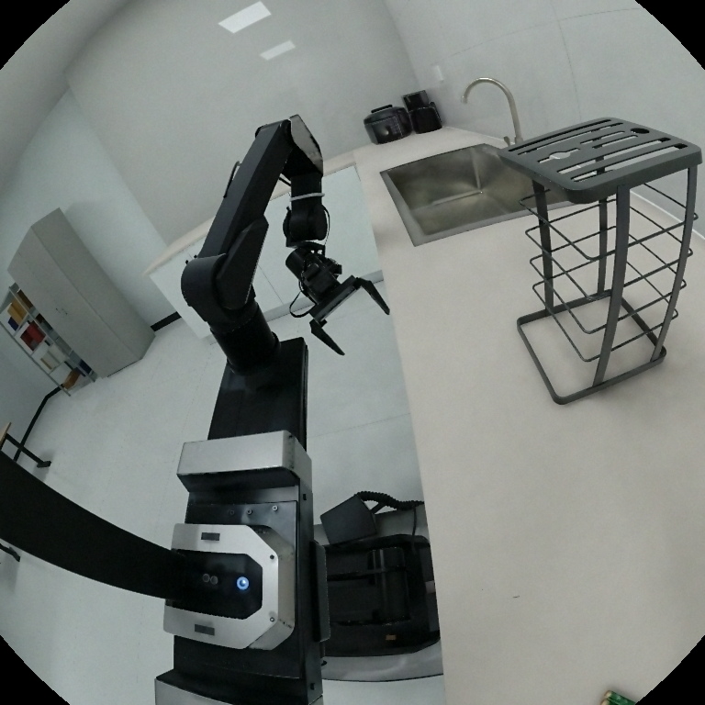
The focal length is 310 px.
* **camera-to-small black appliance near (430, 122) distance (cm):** 141
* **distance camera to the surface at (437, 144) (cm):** 113
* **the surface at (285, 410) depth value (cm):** 43
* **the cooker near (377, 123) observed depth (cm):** 144
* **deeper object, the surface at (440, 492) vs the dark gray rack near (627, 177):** surface at (440, 492)
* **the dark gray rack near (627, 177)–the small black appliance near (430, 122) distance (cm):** 182
